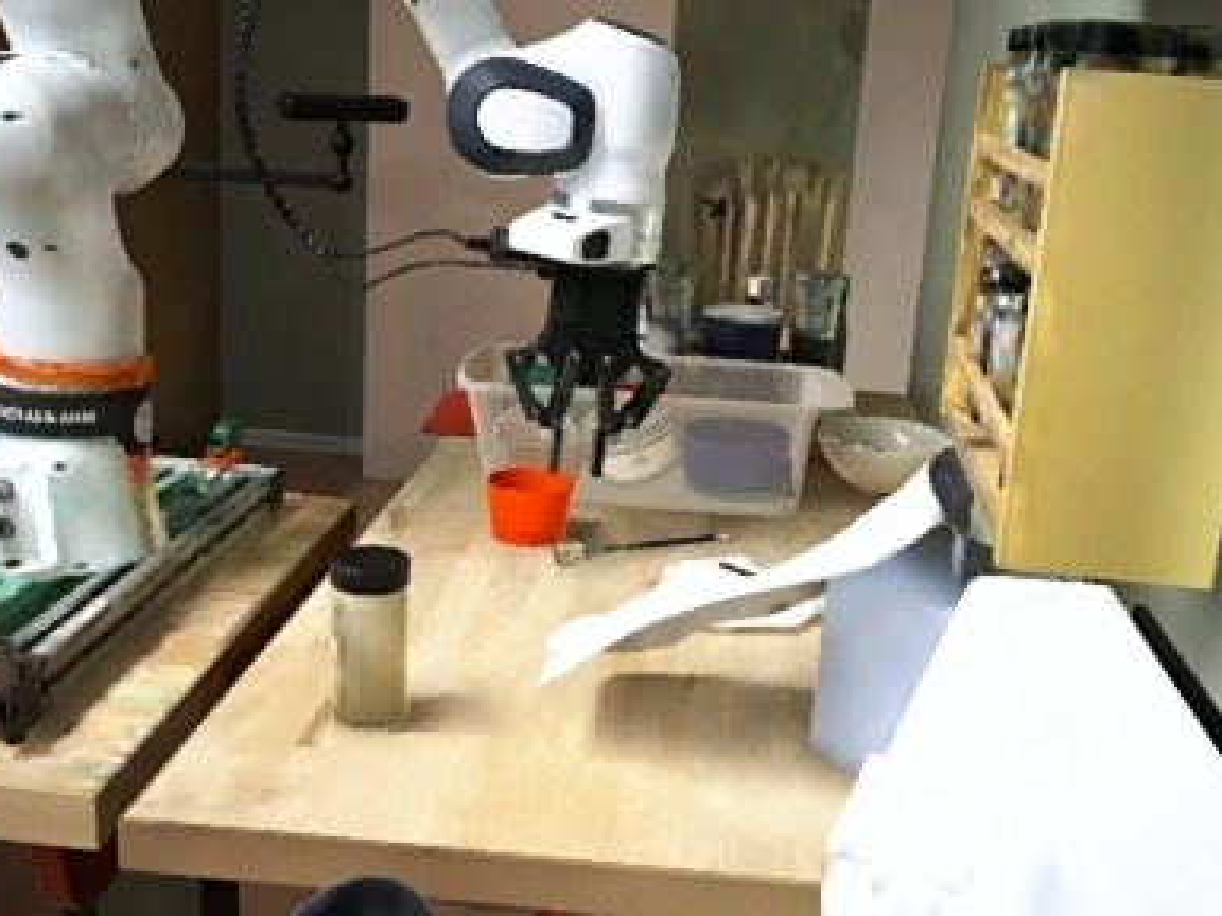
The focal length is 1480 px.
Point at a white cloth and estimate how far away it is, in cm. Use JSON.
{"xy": [580, 644], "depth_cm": 90.2}
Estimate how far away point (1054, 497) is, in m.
0.67
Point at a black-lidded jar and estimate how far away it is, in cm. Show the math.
Position in the image: (383, 656)
Opposite edges: (330, 656), (406, 656)
Size in the image = 406 - 330 = 76 px
Actual size ≈ 4.5 cm
Depth = focal length * actual size / size in the image = 1480 * 4.5 / 76 = 87.6 cm
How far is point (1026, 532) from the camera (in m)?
0.68
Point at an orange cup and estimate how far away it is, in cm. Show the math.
Position in the image: (526, 500)
Opposite edges: (487, 507), (569, 507)
Size in the image = 569 - 487 = 82 px
Actual size ≈ 6.9 cm
Depth = focal length * actual size / size in the image = 1480 * 6.9 / 82 = 124.5 cm
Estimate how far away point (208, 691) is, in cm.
110.2
